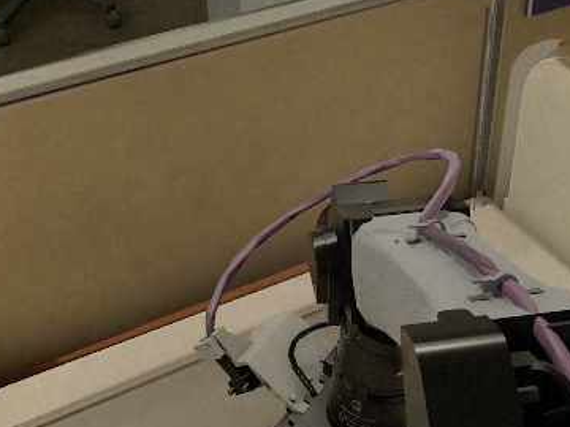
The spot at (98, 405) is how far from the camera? Roughly 0.808m.
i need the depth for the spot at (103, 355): Roughly 0.860m.
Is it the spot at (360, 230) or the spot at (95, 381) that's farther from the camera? The spot at (95, 381).
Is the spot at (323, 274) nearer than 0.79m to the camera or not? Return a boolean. True
